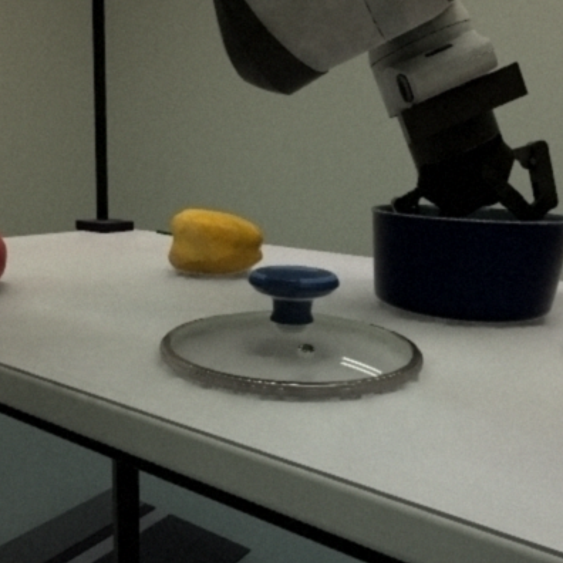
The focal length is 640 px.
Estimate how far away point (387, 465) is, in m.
0.272
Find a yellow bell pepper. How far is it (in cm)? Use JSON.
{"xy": [192, 250], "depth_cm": 67.4}
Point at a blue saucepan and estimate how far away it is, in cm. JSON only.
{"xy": [461, 267], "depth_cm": 50.2}
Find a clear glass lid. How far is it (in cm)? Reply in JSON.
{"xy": [262, 349], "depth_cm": 37.5}
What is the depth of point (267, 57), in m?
0.459
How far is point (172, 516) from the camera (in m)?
1.584
